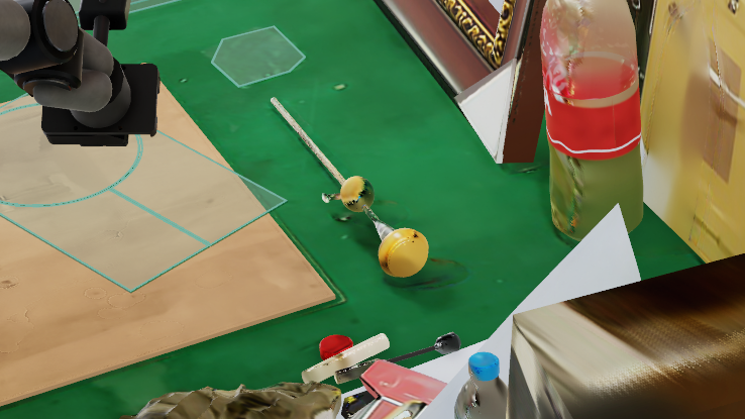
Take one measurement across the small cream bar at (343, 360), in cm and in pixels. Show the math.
Actual span ≈ 8.9 cm
Edge pixels: (302, 380), (387, 339)
Span in the image = √((387 − 302)² + (380 − 339)²) = 94 px
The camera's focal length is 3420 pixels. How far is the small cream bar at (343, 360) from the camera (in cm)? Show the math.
Distance from the camera = focal length × actual span ÷ span in the image = 3420 × 8.9 ÷ 94 = 323.8 cm
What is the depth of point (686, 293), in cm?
248.0
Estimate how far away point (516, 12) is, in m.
3.25
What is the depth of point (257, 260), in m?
3.17
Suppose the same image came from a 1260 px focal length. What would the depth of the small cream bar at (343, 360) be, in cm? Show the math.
Distance from the camera = focal length × actual span ÷ span in the image = 1260 × 8.9 ÷ 94 = 119.3 cm
